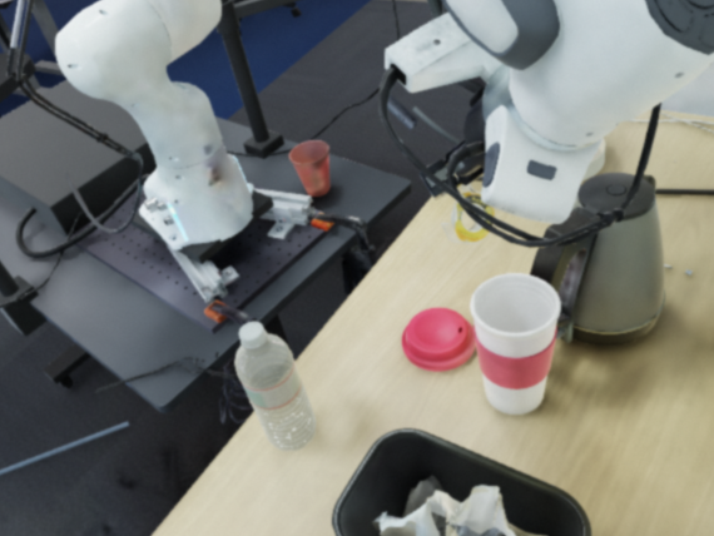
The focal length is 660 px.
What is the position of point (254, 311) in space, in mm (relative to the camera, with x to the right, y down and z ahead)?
(-164, 69, 1037)

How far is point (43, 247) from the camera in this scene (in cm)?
127.2

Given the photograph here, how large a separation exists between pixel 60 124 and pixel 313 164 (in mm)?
674

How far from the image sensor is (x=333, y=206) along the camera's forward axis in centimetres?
120.4

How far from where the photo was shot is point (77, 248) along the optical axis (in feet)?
4.095

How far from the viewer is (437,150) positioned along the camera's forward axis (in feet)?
8.641

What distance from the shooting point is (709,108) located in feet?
3.814

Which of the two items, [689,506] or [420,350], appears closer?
[689,506]

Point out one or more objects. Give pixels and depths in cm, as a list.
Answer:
- red cup lid [442,348]: 83.0 cm
- clear water bottle [269,373]: 68.2 cm
- black cable [712,192]: 98.9 cm
- white wrapper [412,535]: 56.7 cm

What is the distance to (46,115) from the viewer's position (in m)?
1.504

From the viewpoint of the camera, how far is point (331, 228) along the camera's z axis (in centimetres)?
114.7

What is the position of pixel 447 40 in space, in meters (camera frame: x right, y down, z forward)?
(0.068, -0.171, 0.507)

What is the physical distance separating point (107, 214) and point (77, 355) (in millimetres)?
932

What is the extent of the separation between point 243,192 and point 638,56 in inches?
31.69

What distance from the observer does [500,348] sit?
0.688m

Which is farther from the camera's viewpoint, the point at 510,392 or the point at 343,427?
the point at 343,427

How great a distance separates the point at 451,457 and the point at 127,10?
26.45 inches

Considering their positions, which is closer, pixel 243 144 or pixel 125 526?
pixel 243 144
